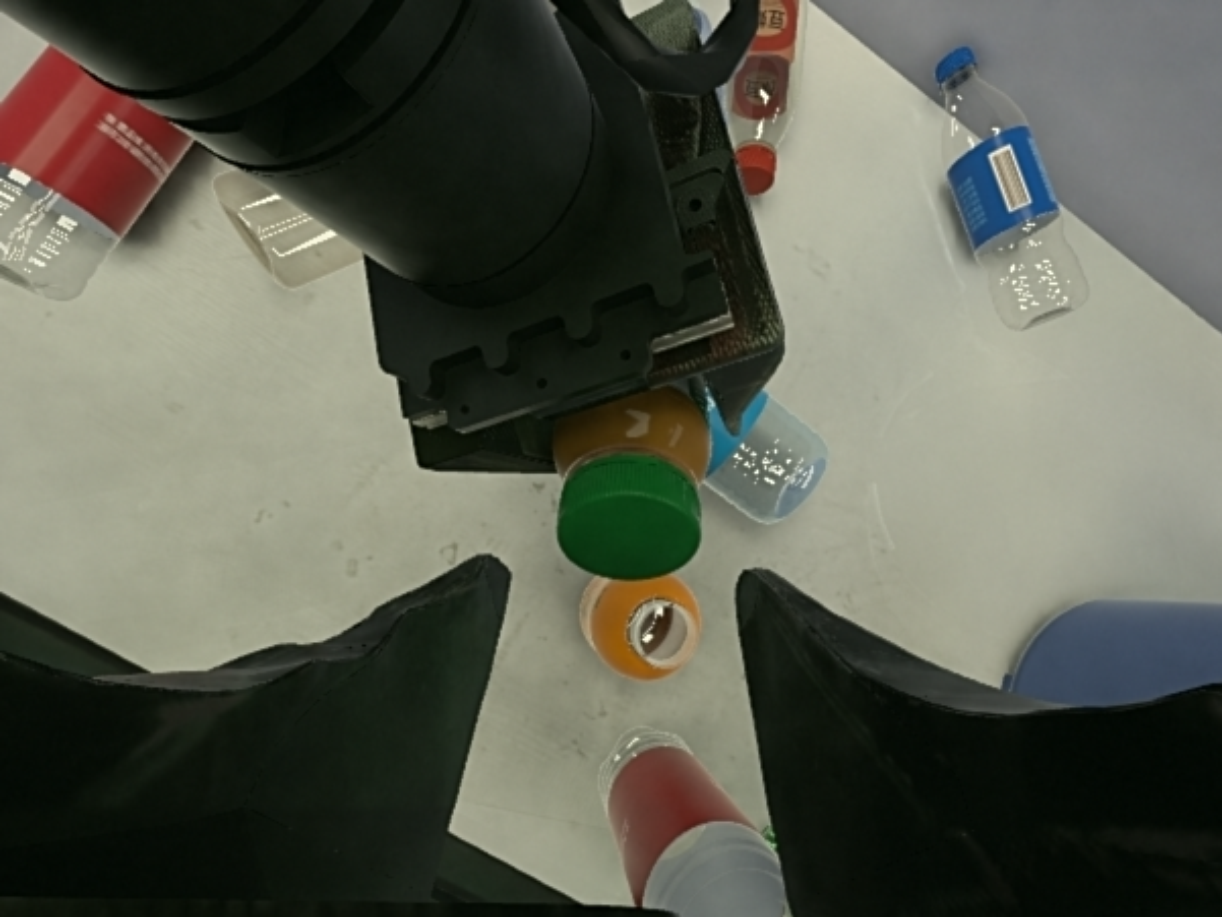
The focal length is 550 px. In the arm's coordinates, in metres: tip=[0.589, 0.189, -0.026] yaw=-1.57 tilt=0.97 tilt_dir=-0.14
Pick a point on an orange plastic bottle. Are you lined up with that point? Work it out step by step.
Orange plastic bottle: pixel (657, 633)
Where the gripper would land if lowered straight down: (617, 549)
Offset right in the picture ≈ 0.068 m
Offset up in the picture ≈ -0.055 m
Picture right, in the arm's axes = (cos(yaw), sin(yaw)) = (cos(-1.57), sin(-1.57)) = (0.001, -1.000)
Picture up, in the arm's axes = (-sin(yaw), cos(yaw)) = (1.000, 0.001)
Move = offset right · picture right + offset up · picture up = 0.068 · (0.001, -1.000) + (-0.055) · (1.000, 0.001) = (-0.055, -0.068) m
New position = tip + move = (0.589, 0.189) + (-0.055, -0.068) = (0.534, 0.121) m
Distance to move = √((-0.055)² + (-0.068)²) = 0.087 m
Lined up (within 0.02 m)? 0.087 ≥ 0.02, so no
